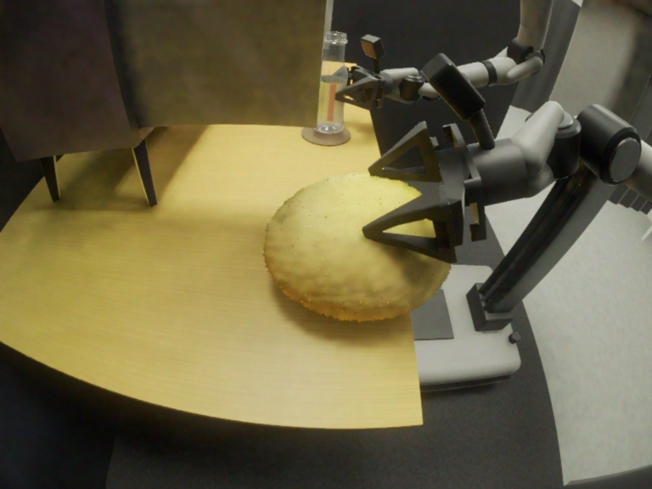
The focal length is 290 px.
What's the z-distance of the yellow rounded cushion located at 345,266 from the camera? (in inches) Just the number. 9.6
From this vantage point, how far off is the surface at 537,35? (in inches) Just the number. 16.5
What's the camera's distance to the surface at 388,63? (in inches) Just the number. 51.9
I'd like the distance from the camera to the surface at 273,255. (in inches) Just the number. 10.7
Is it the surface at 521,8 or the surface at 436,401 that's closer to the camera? surface at 521,8
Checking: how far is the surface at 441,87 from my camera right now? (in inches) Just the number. 6.6
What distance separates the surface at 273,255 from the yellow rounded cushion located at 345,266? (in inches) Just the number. 2.8
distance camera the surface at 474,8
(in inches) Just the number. 40.0
